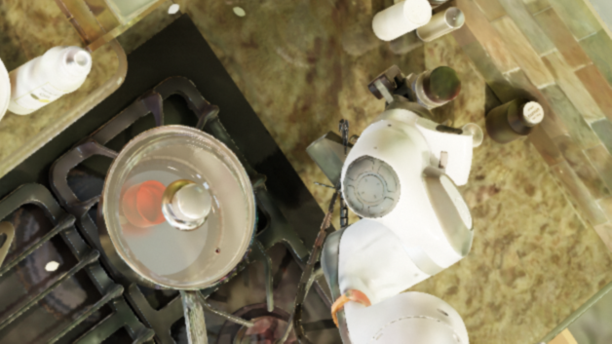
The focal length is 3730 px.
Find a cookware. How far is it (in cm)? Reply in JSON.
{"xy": [173, 197], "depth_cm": 428.8}
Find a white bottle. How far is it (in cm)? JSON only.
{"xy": [28, 87], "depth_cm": 416.0}
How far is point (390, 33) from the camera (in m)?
4.608
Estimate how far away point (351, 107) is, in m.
4.602
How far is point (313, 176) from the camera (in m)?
4.563
